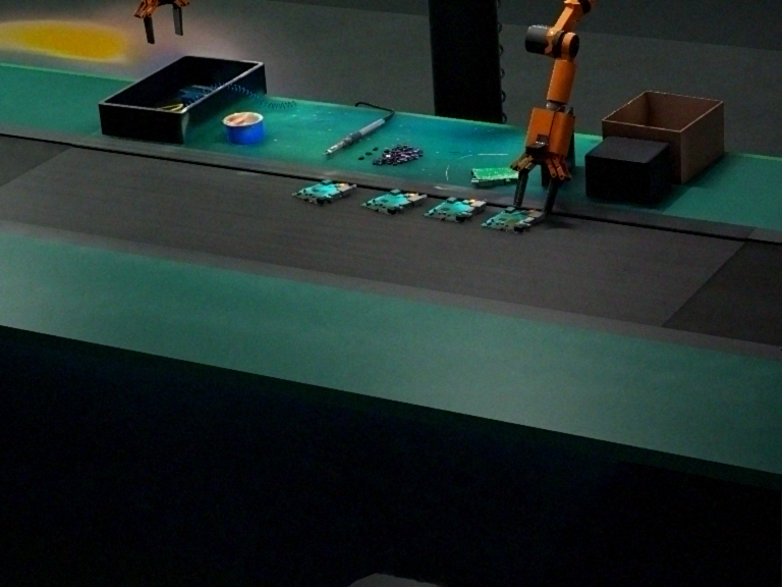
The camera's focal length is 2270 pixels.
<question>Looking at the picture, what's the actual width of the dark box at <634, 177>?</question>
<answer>approx. 0.2 meters</answer>
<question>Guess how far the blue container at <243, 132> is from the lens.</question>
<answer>approx. 5.0 meters</answer>
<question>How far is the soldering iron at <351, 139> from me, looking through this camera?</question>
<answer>approx. 4.9 meters</answer>
